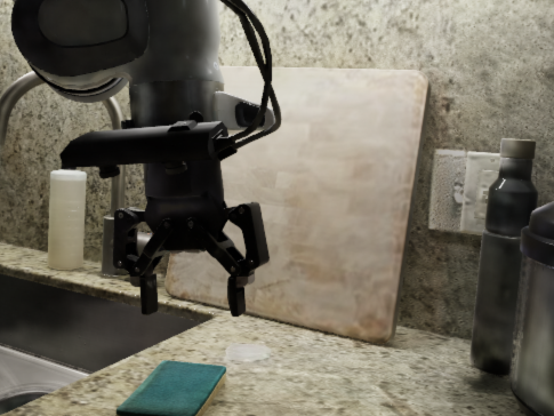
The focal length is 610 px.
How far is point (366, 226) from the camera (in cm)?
85.2
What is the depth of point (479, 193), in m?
0.84
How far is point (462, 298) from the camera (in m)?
0.87
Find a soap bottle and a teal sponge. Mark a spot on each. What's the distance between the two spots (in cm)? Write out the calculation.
Soap bottle: pixel (65, 236), depth ≈ 109.3 cm
Teal sponge: pixel (187, 401), depth ≈ 58.7 cm
Offset across the image ≈ 32.3 cm
Depth offset = 109.3 - 58.7 = 50.6 cm
Straight-line distance = √(offset across the image² + depth offset²) = √(32.3² + 50.6²) = 60.0 cm
